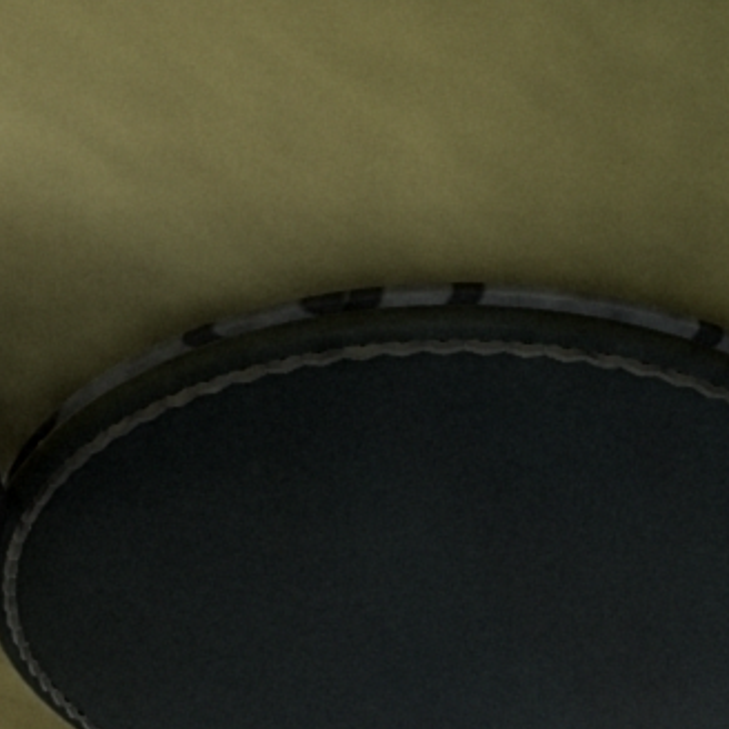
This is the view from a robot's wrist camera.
Prompt: is the coaster near [632, 603] more distant from the lens than point [461, 414]
Response: yes

Prompt: Checking: how far is point [272, 665] from my camera right now? Give it in centimetres.
Response: approximately 14.4 cm

Prompt: How far off is the coaster near [632, 603] from point [321, 58]? Give it in centimetres.
Response: approximately 7.1 cm

Prompt: I want to know how far point [338, 492] is from point [461, 414]. Give it in centimetres.
Response: approximately 1.6 cm

Prompt: how far between point [554, 552] and point [241, 312]
Give it in centimetres.
Response: approximately 4.2 cm

Prompt: Does point [321, 58] appear closer to the camera than point [554, 552] in this picture?
Response: yes

